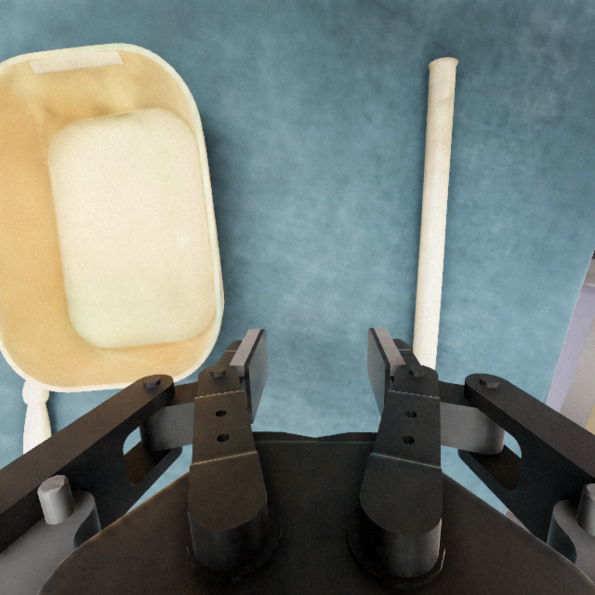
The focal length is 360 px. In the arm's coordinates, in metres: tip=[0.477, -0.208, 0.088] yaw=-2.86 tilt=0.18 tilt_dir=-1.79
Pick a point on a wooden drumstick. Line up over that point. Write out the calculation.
Wooden drumstick: at (429, 218)
Spot straight below the gripper: (305, 315)
Error right in the image ≈ 0.078 m
Error up in the image ≈ 0.062 m
Image right, in the arm's axes = (cos(yaw), sin(yaw)) = (cos(-2.86), sin(-2.86)) = (-0.961, -0.278)
Image up, in the arm's axes = (-sin(yaw), cos(yaw)) = (0.278, -0.961)
Move = error right × image right + error up × image up = 0.078 × (-0.961, -0.278) + 0.062 × (0.278, -0.961) = (-0.058, -0.081) m
Goal = tip + move = (0.477, -0.208) + (-0.058, -0.081) = (0.419, -0.289) m
Length of the move = √((-0.058)² + (-0.081)²) = 0.100 m
Lined up to begin with (within 0.02 m)? 0.100 ≥ 0.02, so no
